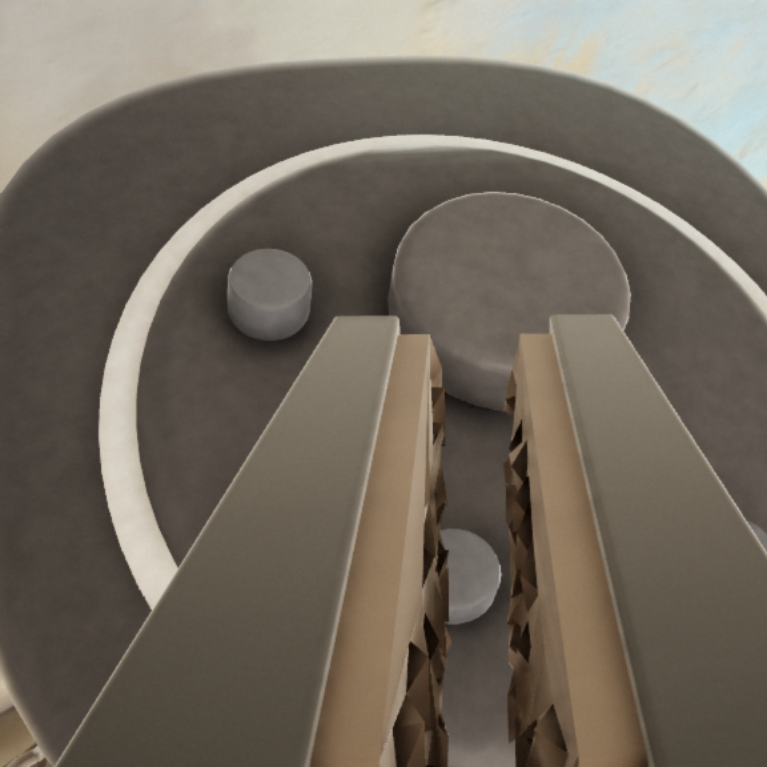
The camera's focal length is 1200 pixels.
Checking alignment with pixel [124, 480]: does the arm go left or right?
A) right
B) left
B)
What is the separation between the fingertips and pixel [251, 80]?
A) 6.7 cm
B) 24.8 cm
C) 12.9 cm
D) 3.5 cm
C)
how far forward must the claw go to be level with pixel [124, 480]
A) 11.8 cm
B) 5.4 cm
B)
